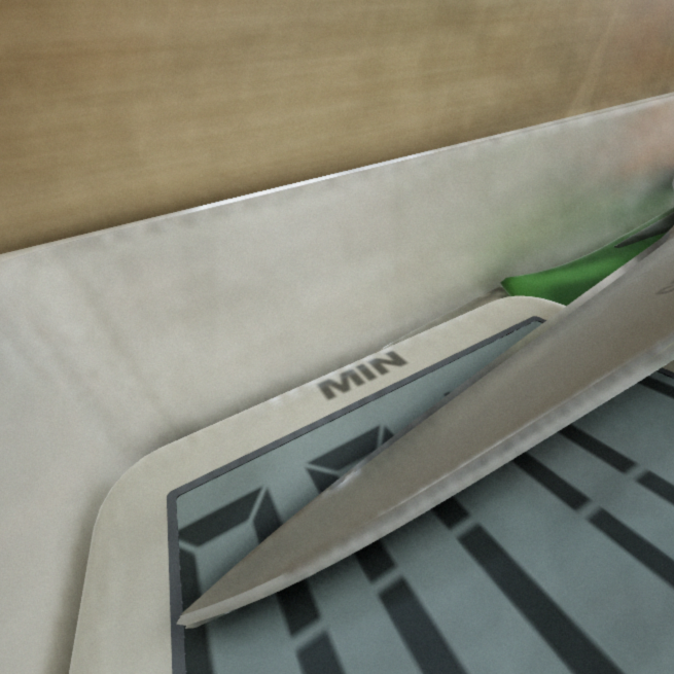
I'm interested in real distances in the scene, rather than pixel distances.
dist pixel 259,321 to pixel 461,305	2 in
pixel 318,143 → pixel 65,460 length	3 in
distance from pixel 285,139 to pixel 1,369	2 in
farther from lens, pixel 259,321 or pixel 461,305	pixel 461,305
